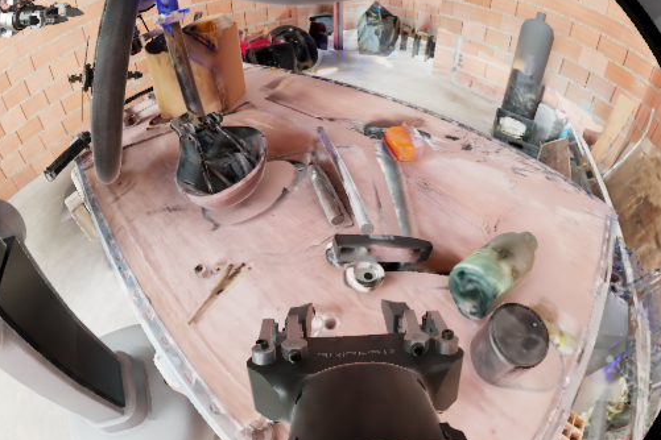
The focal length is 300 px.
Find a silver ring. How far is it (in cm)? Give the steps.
Pixel: (360, 278)
Edges: (346, 275), (383, 275)
Span in the image = 383 - 346 = 37 px
True span ≈ 3.8 cm
Depth = focal length * true span / span in the image = 300 * 3.8 / 37 = 30.8 cm
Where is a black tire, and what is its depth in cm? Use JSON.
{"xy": [100, 121], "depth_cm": 28.1}
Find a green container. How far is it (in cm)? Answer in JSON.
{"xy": [505, 266], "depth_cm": 26.3}
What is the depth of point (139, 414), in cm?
66.5
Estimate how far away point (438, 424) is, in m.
0.068
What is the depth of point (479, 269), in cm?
25.9
